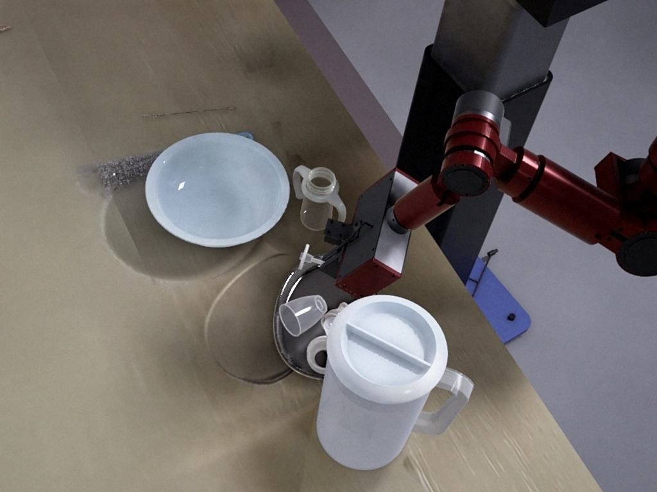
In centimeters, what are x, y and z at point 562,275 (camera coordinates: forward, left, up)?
(229.1, -57.5, -7.2)

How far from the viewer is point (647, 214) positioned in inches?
44.55

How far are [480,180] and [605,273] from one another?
1.38 m

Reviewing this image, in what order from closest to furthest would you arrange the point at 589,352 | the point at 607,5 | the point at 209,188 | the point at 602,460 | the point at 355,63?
the point at 209,188 < the point at 602,460 < the point at 589,352 < the point at 355,63 < the point at 607,5

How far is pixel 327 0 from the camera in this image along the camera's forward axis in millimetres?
2768

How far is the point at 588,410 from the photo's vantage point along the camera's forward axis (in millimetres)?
2090

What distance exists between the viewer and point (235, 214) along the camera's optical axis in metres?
1.37

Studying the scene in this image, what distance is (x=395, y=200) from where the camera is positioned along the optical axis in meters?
1.16

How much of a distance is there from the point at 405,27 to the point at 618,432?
1.32 meters

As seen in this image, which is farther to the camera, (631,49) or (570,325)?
(631,49)

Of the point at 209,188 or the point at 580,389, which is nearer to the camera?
the point at 209,188

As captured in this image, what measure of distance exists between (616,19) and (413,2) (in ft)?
2.05

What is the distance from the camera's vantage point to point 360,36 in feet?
8.85

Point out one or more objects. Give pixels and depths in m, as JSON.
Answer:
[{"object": "pale blue bowl", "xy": [214, 210], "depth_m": 1.368}, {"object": "baby bottle", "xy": [327, 196], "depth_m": 1.306}, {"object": "clear bottle cap", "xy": [300, 308], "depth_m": 1.243}, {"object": "pitcher lid", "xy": [392, 341], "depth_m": 1.045}, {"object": "white collar ring", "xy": [314, 348], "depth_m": 1.259}]

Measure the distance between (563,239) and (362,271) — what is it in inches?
53.32

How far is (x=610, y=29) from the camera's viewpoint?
9.242 feet

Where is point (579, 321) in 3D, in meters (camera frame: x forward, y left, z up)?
(2.220, -0.598, -0.181)

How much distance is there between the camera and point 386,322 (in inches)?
41.66
